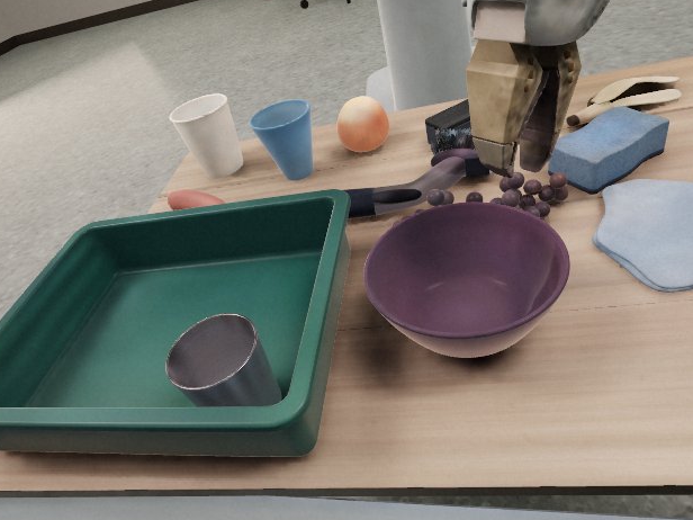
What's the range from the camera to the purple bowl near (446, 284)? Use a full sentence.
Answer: From the lens, the purple bowl near (446, 284) is about 0.460 m away.
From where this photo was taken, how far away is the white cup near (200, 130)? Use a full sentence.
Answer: The white cup near (200, 130) appears at a camera distance of 0.695 m.
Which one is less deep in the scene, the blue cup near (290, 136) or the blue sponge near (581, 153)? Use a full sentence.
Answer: The nearer to the camera, of the blue cup near (290, 136) and the blue sponge near (581, 153), is the blue sponge.
